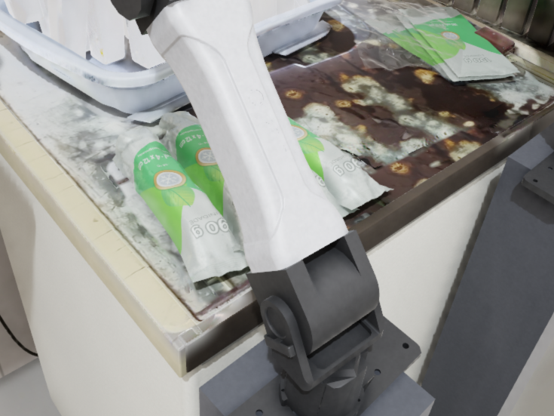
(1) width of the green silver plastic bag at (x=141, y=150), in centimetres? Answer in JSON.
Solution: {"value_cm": 5.4}
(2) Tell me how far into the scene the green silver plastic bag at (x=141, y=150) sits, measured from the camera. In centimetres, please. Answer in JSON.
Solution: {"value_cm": 65.6}
